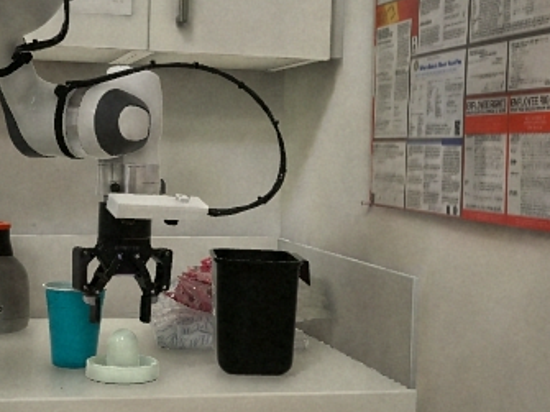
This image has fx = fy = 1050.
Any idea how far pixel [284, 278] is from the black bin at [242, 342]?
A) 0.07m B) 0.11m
B) 0.11m
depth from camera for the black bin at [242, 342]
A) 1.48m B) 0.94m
A) 1.48m
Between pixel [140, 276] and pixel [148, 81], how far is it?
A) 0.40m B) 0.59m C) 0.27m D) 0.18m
C) 0.27m
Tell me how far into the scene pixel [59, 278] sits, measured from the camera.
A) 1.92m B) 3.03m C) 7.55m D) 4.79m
A) 1.92m
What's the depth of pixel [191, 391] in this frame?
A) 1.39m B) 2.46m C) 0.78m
A) 1.39m
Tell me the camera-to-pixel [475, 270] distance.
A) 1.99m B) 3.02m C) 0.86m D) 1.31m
D) 1.31m
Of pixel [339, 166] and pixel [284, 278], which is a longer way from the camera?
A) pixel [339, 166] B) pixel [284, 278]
A) pixel [339, 166]
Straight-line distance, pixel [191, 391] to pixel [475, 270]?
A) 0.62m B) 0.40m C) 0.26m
B) 0.40m
